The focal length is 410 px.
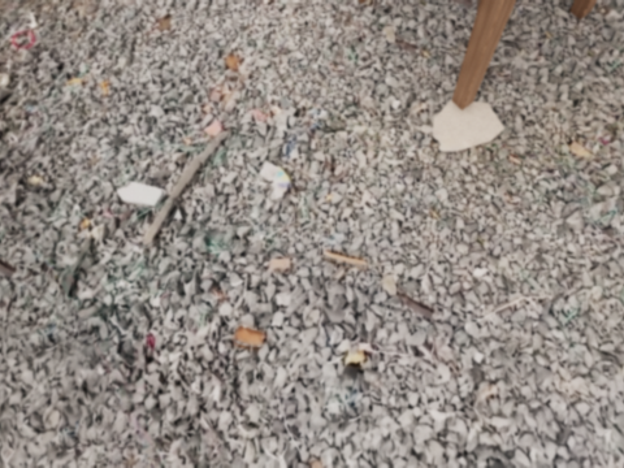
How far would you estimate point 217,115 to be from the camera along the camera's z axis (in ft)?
3.155

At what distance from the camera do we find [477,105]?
0.880 metres

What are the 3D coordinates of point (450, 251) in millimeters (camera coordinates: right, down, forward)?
(283, 36, 820)

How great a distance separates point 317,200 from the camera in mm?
884

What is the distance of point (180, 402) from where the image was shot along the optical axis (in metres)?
0.824

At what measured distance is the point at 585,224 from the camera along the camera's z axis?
2.603 feet

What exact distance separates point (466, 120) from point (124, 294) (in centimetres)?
81.2

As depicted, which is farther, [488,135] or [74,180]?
[74,180]

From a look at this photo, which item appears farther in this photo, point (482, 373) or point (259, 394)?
point (259, 394)

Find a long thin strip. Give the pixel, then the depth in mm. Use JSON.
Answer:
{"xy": [164, 213], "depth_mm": 916}

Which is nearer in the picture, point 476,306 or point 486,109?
point 476,306

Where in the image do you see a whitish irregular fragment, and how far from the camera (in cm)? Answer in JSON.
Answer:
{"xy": [269, 173], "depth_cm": 89.9}

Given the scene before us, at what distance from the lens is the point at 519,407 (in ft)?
2.428

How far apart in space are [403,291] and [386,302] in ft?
0.138

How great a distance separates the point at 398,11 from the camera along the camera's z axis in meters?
0.952

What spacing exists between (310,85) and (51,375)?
2.645 ft

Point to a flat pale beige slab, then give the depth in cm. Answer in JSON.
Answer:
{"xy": [455, 138], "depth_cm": 86.3}

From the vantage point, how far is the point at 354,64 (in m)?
0.935

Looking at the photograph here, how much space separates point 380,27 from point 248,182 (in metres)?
0.471

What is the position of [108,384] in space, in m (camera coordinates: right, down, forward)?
(-0.397, 0.296, 0.854)
